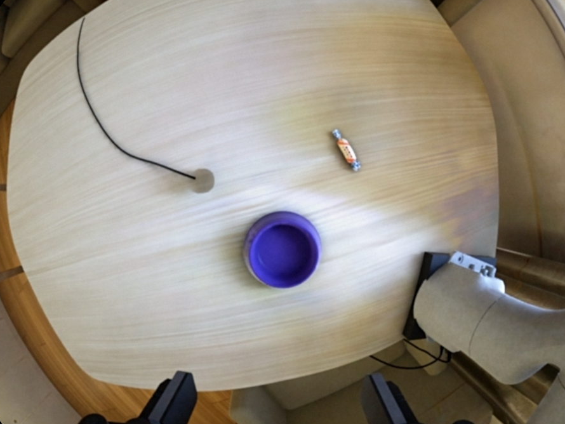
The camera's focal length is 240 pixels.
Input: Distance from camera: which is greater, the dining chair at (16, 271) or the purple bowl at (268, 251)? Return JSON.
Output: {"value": "dining chair"}
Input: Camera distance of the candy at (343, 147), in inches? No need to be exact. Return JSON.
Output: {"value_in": 14}
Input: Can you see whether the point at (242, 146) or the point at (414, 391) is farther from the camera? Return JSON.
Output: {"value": "point at (414, 391)"}
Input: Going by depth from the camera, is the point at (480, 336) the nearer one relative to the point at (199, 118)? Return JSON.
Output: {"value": true}
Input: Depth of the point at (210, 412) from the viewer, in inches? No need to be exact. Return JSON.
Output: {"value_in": 47}
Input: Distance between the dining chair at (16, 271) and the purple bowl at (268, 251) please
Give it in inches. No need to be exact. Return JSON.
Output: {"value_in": 45}
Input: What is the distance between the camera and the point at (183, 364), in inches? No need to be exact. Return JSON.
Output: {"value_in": 15}
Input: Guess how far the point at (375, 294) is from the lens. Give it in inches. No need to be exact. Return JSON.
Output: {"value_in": 15}
